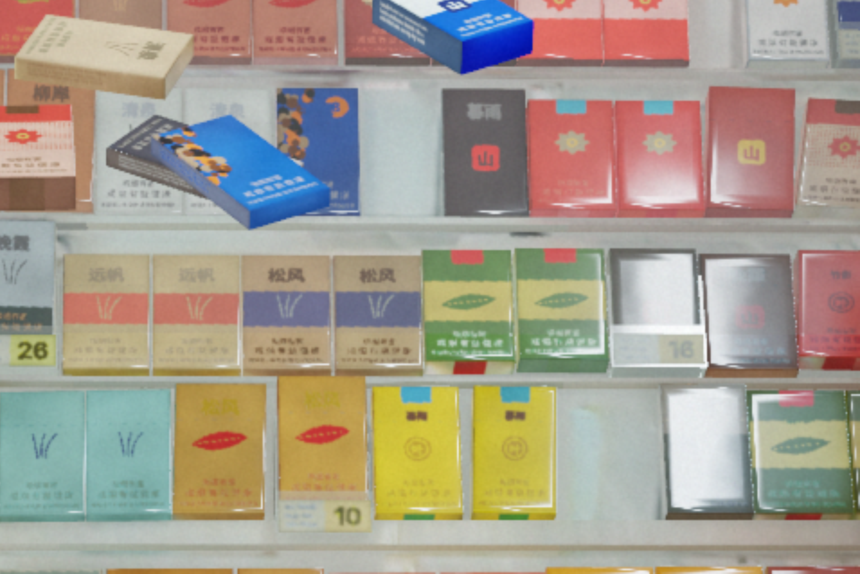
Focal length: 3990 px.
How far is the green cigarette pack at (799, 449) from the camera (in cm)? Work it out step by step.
Real size ≈ 8.2 cm
Opposite edges: (796, 390), (803, 519)
Apparent size = √((803 − 796)² + (519 − 390)²) = 129 px
Depth = focal length × real size ÷ apparent size = 3990 × 8.2 ÷ 129 = 253.6 cm
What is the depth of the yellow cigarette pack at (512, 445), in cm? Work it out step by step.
Real size ≈ 8.4 cm
Opposite edges: (512, 386), (512, 519)
Apparent size = 519 − 386 = 133 px
Depth = focal length × real size ÷ apparent size = 3990 × 8.4 ÷ 133 = 252.0 cm
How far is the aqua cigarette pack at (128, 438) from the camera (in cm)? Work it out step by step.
Real size ≈ 8.3 cm
Opposite edges: (128, 390), (128, 521)
Apparent size = 521 − 390 = 131 px
Depth = focal length × real size ÷ apparent size = 3990 × 8.3 ÷ 131 = 252.8 cm
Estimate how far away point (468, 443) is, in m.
2.444
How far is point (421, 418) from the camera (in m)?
2.428
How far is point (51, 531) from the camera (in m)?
2.398
